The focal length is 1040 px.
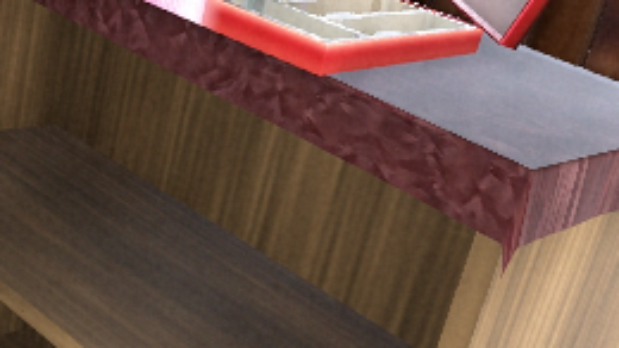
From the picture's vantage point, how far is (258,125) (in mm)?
1178

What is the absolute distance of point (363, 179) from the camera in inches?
43.09

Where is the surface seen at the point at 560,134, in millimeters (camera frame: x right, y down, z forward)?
(163, -26, 690)

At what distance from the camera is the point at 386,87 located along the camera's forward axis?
0.70 meters

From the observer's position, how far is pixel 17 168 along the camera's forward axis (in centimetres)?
124.6

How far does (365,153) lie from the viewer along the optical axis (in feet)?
2.20

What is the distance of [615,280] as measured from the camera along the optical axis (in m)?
0.83

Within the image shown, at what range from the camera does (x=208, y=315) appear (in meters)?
1.03

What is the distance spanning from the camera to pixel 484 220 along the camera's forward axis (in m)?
0.62

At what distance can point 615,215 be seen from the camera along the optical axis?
2.516 feet
